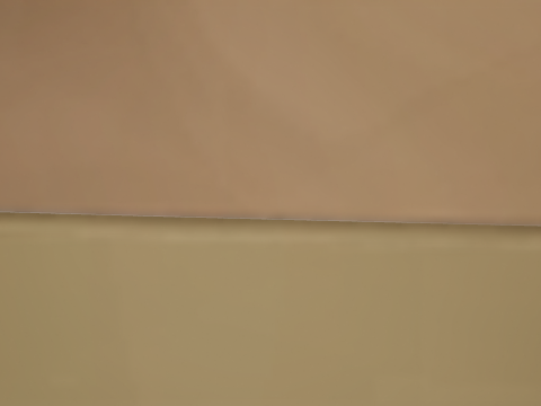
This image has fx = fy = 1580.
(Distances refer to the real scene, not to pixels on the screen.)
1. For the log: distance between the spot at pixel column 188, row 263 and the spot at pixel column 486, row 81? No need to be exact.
0.06 m
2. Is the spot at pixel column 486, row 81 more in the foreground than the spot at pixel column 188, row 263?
yes
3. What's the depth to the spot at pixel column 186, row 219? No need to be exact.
0.26 m
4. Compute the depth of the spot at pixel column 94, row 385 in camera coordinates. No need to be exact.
0.29 m
